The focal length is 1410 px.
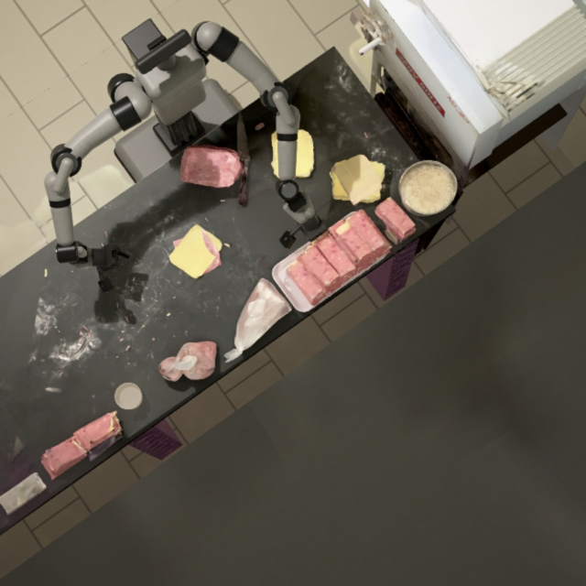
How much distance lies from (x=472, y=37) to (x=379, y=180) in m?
0.574

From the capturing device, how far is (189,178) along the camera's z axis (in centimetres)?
450.4

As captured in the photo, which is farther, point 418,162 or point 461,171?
point 461,171

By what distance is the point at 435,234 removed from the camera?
5.279 meters

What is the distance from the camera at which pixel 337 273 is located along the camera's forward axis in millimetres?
4362

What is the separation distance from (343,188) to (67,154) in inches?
36.06

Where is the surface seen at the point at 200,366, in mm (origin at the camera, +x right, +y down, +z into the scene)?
(-286, 229, 4399)

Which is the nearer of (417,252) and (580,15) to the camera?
(580,15)

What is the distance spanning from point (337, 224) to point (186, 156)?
0.541m

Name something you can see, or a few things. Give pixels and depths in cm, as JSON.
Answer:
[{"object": "yellow cheese slice", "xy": [190, 245], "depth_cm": 453.3}, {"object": "pink ham slices", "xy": [206, 163], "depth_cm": 450.8}, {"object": "pale cheese slice", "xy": [355, 169], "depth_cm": 452.1}]

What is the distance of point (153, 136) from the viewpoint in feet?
17.565

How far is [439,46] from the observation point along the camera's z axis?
13.881ft

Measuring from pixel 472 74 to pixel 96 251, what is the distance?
1258mm

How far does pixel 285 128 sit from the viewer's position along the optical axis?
4230mm

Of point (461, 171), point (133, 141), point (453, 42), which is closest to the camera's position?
point (453, 42)

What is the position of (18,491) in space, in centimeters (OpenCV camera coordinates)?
(-84.4, 61.0, 435.4)

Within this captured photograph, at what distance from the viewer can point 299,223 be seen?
438.7cm

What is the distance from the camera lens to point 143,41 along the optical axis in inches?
170.75
